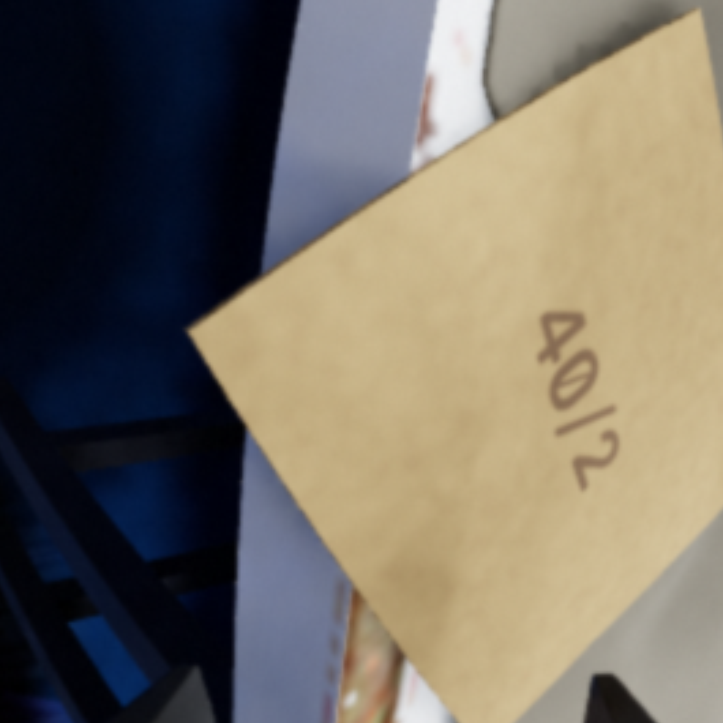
Input: what is distance of the brown paper slip @ (571, 377) to the camera
Measure in cm. Roughly is fine.
Output: Approx. 11 cm.
Input: I need to know which of pixel (705, 500) and pixel (342, 235) is farther from the camera.
Output: Pixel (705, 500).
Input: Of pixel (361, 503) and pixel (50, 623), which one is farther from the camera?
Output: Pixel (50, 623).
Input: Can you tell how far pixel (252, 211) is from the camera in cm? Roughly is fine.
Output: Approx. 99 cm.
Input: For this image, is pixel (53, 697) less than 40 cm away from the camera? Reply YES or NO.
Output: NO.
Input: what is distance of pixel (25, 593) to the camera
Measure in cm. Roughly is fine.
Output: Approx. 74 cm.
Input: Can you estimate how far the brown paper slip @ (571, 377) is from pixel (50, 623) in cm? Roughly is fine.
Output: Approx. 73 cm.
